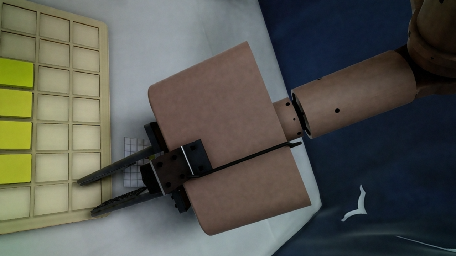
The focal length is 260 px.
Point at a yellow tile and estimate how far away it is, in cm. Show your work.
Pixel: (22, 71)
Opposite edges: (14, 87), (17, 60)
Apparent size = sqrt((17 - 14)^2 + (87 - 60)^2) = 27 px
Actual size ≈ 2.6 cm
Distance from the camera = focal length * actual size / apparent size = 260 * 2.6 / 27 = 25.0 cm
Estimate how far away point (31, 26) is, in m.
0.267
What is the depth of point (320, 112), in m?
0.206
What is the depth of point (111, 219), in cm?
28.1
